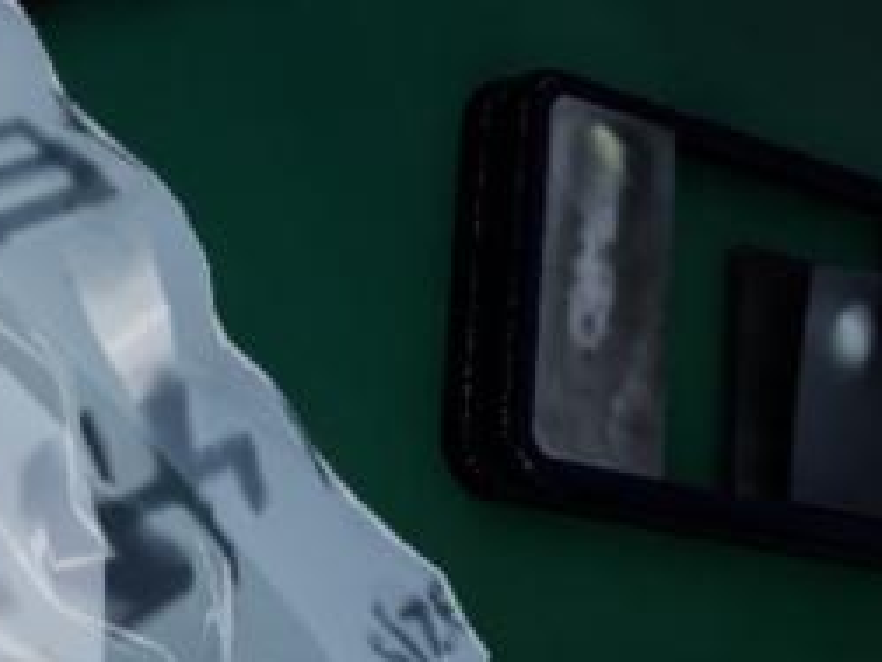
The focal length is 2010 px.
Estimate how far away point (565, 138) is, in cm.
33.6
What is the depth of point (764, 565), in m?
0.36
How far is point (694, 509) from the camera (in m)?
0.34
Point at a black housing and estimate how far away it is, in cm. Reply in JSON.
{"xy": [579, 380], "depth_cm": 32.9}
